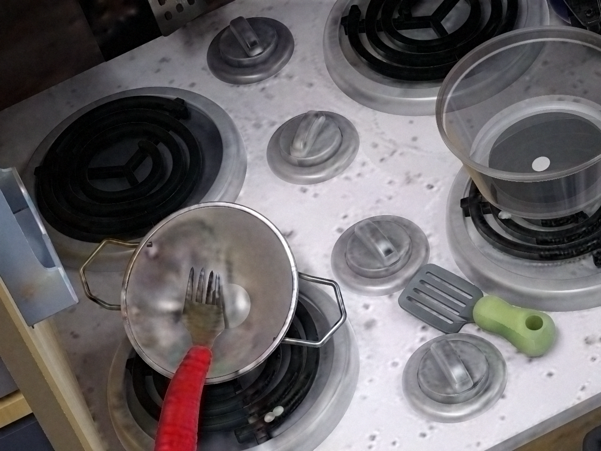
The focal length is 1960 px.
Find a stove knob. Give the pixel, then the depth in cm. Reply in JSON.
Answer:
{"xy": [313, 128], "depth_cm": 112.2}

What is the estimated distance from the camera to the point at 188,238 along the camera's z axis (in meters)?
1.04

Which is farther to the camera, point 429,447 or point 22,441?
point 429,447

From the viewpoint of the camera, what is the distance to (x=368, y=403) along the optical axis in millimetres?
1013

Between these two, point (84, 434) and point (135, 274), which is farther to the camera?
point (135, 274)

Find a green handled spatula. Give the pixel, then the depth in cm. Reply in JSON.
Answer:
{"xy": [504, 316], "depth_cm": 100.5}

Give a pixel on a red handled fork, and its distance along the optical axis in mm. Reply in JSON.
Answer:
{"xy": [174, 430], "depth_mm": 971}

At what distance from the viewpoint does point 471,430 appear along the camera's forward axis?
0.99m

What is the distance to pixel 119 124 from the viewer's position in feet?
3.80

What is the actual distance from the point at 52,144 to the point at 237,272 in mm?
179

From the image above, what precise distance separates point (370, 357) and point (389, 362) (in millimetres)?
11

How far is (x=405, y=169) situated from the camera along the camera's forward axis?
1.11 m

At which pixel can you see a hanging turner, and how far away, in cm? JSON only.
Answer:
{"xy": [174, 21], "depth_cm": 114.0}

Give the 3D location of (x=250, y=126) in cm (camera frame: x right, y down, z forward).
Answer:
(-2.9, -5.9, 116.1)

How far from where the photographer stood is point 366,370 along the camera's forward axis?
1027 millimetres

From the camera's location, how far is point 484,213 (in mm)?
1066

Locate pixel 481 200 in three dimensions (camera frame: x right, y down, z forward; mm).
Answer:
(98, -14, 1058)

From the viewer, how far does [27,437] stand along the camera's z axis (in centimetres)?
86.0

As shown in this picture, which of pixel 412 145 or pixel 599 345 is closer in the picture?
pixel 599 345

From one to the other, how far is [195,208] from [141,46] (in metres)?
0.23

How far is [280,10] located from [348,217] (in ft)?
0.60
